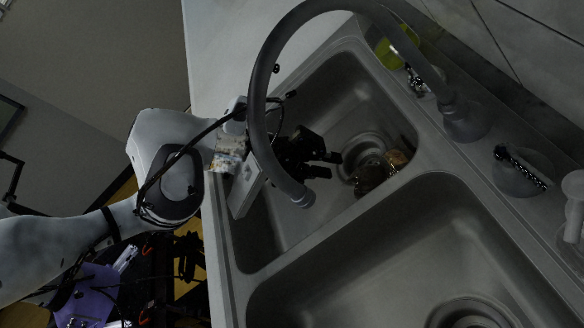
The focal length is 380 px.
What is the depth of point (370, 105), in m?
0.854
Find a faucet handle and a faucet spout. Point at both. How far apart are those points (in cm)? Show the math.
Faucet handle: pixel (509, 154), depth: about 40.5 cm
Faucet spout: pixel (298, 190), depth: about 38.9 cm
Difference across the image: about 22.9 cm
Depth difference = 40.5 - 38.9 = 1.6 cm
Distance = sqrt(difference across the image^2 + depth difference^2) = sqrt(22.9^2 + 1.6^2) = 23.0 cm
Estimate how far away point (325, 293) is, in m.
0.698
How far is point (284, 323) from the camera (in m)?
0.715
